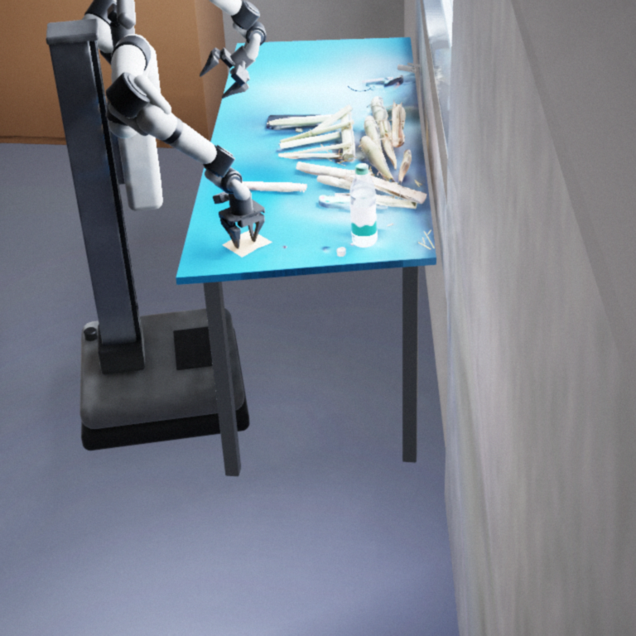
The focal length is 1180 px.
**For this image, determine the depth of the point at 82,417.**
approx. 3.38 metres

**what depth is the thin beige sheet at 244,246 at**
approx. 3.01 metres

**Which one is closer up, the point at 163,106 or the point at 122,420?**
the point at 163,106

